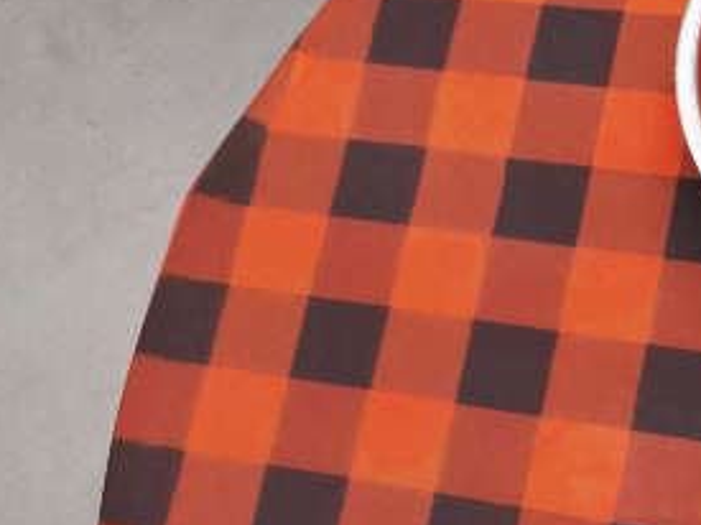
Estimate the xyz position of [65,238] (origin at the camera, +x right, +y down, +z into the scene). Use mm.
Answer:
(-304, -25, 1611)

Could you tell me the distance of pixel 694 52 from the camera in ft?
1.936

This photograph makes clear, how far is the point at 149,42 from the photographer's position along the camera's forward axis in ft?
5.426

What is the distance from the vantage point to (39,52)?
5.551ft

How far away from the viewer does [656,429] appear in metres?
0.624

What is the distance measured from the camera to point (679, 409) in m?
0.623

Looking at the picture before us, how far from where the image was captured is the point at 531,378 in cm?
64.8

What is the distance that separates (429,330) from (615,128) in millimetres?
128

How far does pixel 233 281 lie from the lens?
2.316 ft

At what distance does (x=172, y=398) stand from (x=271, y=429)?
0.053 m

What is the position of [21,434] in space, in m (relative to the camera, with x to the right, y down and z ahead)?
(-0.338, 0.179, 1.557)

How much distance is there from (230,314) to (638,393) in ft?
0.653

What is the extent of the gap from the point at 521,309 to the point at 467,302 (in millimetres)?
26

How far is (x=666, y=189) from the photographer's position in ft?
2.146

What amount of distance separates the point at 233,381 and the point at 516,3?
0.227 metres

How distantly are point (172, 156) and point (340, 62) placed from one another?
898 mm

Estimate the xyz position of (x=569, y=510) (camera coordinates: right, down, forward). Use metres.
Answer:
(0.095, 0.109, 0.625)

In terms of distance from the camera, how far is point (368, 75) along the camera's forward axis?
0.717 meters
